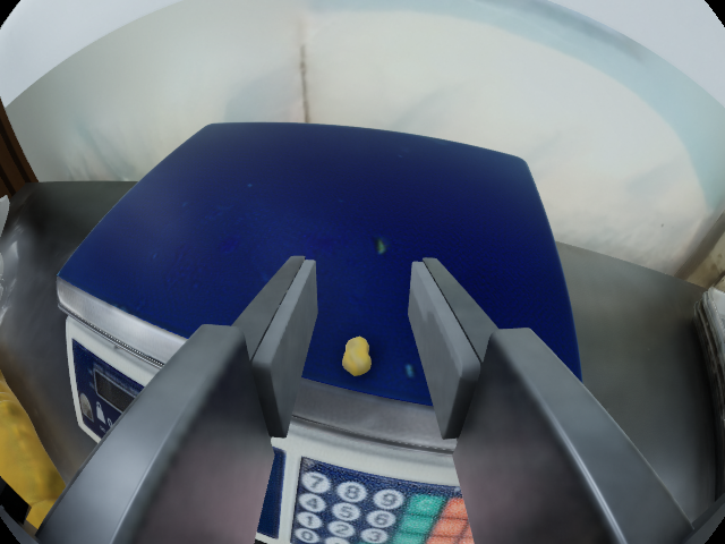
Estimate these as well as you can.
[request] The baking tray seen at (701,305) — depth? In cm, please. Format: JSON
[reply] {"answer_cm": 21.4}
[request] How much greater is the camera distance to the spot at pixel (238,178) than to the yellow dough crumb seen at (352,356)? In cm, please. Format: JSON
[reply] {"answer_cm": 8.4}
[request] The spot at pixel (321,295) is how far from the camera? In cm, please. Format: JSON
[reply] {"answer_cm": 13.2}
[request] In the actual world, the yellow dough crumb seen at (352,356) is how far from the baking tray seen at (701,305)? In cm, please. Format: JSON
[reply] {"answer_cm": 46.9}
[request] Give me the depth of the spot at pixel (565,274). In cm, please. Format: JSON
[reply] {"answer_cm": 29.1}
